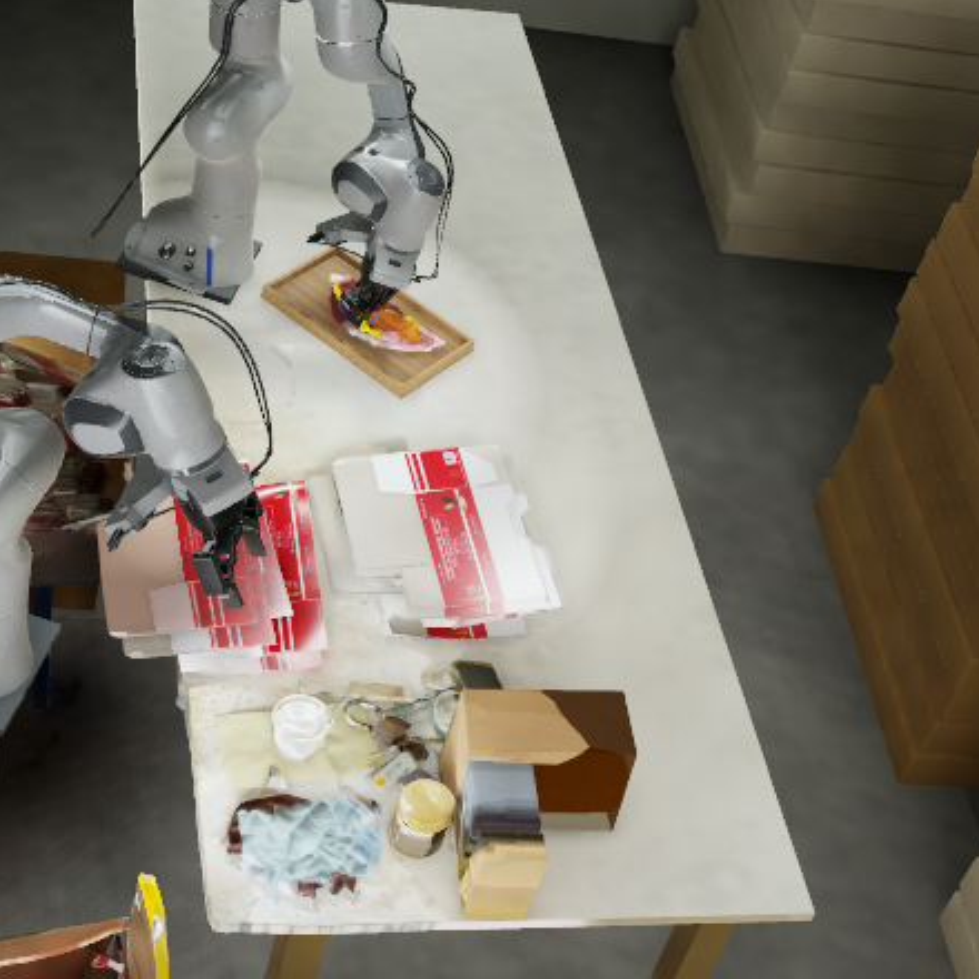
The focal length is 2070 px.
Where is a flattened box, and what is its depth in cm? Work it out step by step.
Location: (392, 526)
Edge pixels: (349, 538), (509, 519)
Span in pixels = √((509 - 349)² + (538 - 519)²) = 161 px
True span ≈ 24.7 cm
Distance = focal length × true span / span in pixels = 2070 × 24.7 / 161 = 317.6 cm
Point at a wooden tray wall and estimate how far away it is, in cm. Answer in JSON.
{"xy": [332, 343], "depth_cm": 344.9}
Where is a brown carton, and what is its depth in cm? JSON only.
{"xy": [581, 795], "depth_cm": 278.3}
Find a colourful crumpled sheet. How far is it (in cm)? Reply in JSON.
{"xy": [414, 337], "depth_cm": 348.4}
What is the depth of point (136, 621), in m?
2.915
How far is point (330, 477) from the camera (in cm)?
321.9
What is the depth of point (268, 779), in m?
2.775
